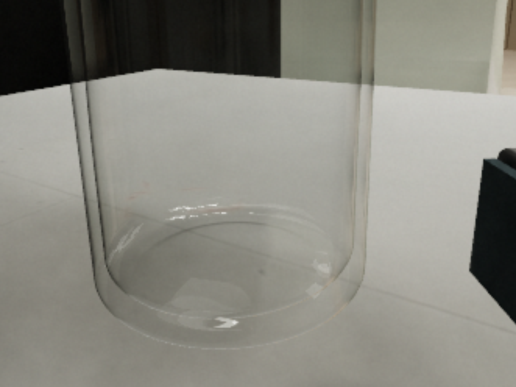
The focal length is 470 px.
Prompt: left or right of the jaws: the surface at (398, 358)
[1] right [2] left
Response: 1

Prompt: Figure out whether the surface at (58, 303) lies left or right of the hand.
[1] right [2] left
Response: 2

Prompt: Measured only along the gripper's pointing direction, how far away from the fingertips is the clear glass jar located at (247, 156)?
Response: 1.5 cm

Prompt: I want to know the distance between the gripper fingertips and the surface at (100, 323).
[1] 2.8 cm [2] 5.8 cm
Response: 2

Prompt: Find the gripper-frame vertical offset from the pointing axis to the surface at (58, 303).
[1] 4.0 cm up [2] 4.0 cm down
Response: 2

